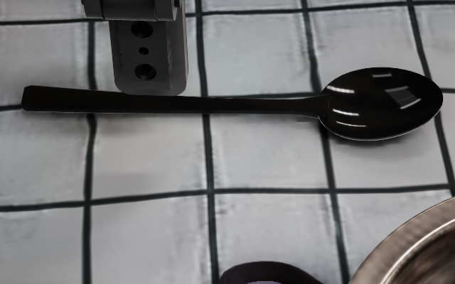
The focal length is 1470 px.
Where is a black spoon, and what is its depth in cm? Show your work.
Location: (371, 106)
Opposite edges: (21, 104), (442, 104)
Size in pixels = 442 − 21 = 421 px
Actual size ≈ 13.8 cm
Depth = focal length × actual size ÷ size in pixels = 1470 × 13.8 ÷ 421 = 48.2 cm
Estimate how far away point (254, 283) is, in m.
0.417
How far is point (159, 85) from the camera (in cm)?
43.9
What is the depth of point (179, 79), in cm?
44.4
